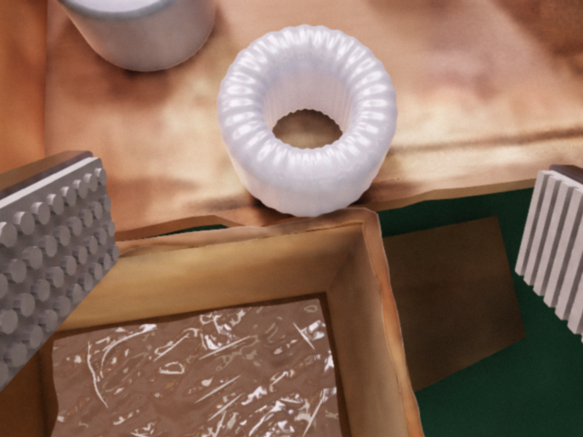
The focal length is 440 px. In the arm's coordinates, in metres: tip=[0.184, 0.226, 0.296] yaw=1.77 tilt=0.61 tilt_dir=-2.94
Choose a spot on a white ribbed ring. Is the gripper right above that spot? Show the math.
White ribbed ring: pixel (317, 56)
Spot straight below the gripper: (306, 302)
Error right in the picture ≈ 0.000 m
Error up in the picture ≈ 0.067 m
Picture right, in the arm's axes = (cos(yaw), sin(yaw)) = (cos(1.77), sin(1.77)) = (-0.198, 0.980)
Picture up, in the arm's axes = (-sin(yaw), cos(yaw)) = (-0.980, -0.198)
Move = error right * picture right + error up * picture up = 0.000 * (-0.198, 0.980) + 0.067 * (-0.980, -0.198) = (-0.066, -0.013) m
Goal = tip + move = (0.184, 0.226) + (-0.066, -0.013) = (0.118, 0.213) m
Length of the move = sqrt((-0.066)^2 + (-0.013)^2) = 0.067 m
Lined up (within 0.02 m)? 0.067 >= 0.02, so no
